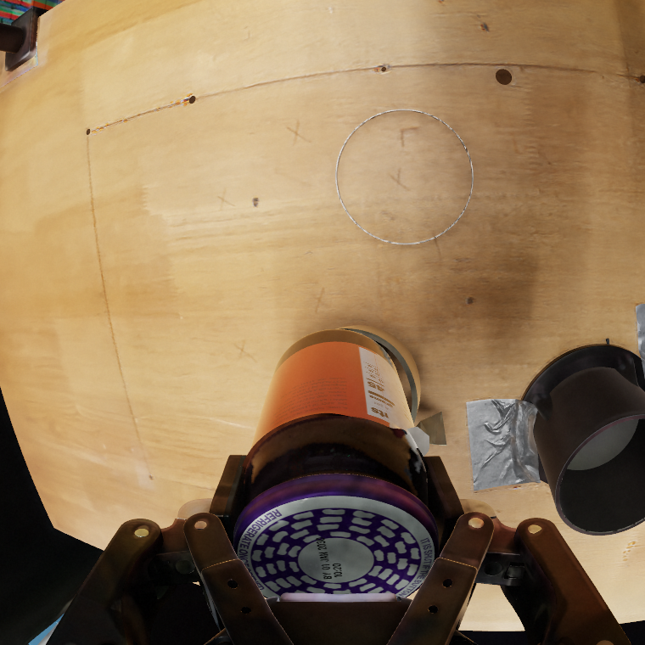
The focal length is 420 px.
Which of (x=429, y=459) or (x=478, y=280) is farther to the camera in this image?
(x=478, y=280)

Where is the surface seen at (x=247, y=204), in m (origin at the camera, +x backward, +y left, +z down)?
(-0.257, 0.047, -0.075)

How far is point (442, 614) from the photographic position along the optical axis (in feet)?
0.255

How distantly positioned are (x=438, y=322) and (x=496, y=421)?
0.076 m

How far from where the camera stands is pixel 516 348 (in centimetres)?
23.4

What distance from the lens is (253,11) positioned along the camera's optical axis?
0.220 metres

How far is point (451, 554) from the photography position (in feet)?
0.331

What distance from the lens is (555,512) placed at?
25.3 cm

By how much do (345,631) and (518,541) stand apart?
60mm

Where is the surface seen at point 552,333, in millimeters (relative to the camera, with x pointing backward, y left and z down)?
(-225, -137, 6)

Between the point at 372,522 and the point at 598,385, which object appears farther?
the point at 598,385

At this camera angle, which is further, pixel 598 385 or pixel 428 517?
pixel 598 385

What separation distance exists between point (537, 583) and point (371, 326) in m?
0.182

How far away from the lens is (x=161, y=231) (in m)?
0.279

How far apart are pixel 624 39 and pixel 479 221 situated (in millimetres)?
154

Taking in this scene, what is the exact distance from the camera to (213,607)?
9.2 centimetres

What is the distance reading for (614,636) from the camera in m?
0.064
